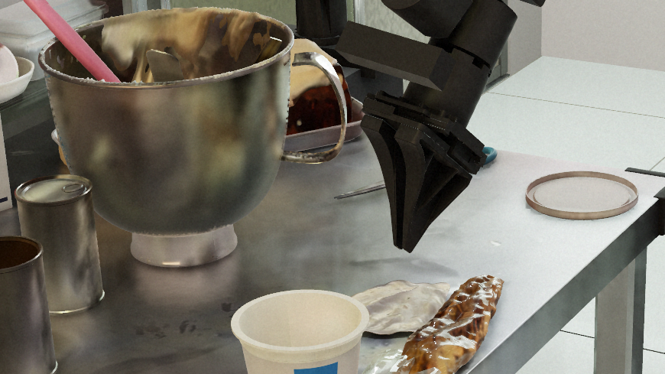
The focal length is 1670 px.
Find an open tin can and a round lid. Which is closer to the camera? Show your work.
Open tin can: pixel (19, 309), depth: about 126.7 cm
Round lid: pixel (576, 187), depth: about 159.1 cm
Comparison: 126.7 < 159.1
Closer to the camera: open tin can
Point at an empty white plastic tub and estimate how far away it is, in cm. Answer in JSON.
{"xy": [322, 328], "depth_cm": 123.9}
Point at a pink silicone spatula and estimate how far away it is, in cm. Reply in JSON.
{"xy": [95, 69], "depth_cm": 147.9}
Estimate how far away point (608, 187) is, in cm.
158.6
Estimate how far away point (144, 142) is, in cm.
137.8
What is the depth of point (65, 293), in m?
1.40
